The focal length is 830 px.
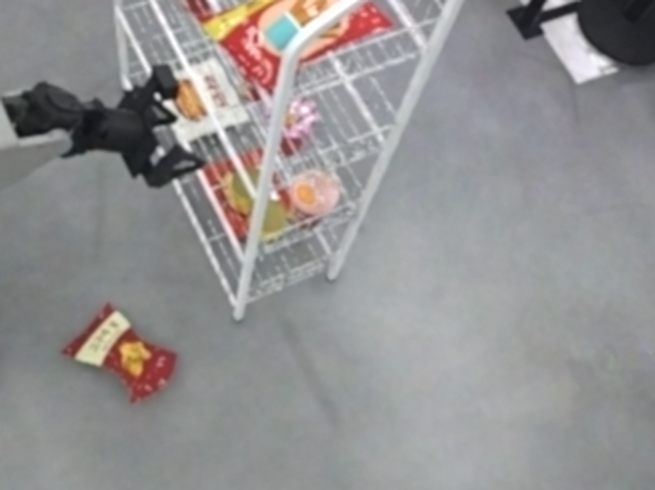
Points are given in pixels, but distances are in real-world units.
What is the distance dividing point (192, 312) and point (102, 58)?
0.745m

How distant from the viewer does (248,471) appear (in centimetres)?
176.4

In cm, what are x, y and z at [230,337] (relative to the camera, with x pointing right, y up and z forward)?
(-22.2, -21.2, 187.9)

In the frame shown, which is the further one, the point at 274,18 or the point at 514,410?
the point at 514,410

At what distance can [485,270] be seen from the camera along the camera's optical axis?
80.70 inches

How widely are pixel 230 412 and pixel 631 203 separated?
117.3 cm

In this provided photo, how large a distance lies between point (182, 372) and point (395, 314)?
514 mm

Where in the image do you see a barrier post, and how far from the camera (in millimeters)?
[634,22], 2399 millimeters

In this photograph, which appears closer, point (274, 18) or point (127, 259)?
point (274, 18)

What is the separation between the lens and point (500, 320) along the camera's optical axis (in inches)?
78.79

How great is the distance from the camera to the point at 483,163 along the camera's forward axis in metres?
2.178

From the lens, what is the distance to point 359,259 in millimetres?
2010

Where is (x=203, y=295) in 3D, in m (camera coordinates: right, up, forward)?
(-0.288, -0.118, 1.910)

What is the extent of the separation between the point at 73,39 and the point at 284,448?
3.917ft

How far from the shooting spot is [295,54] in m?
1.008

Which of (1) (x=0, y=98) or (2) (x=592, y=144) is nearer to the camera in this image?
(1) (x=0, y=98)

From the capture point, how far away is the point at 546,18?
2411 mm

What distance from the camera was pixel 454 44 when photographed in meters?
2.327
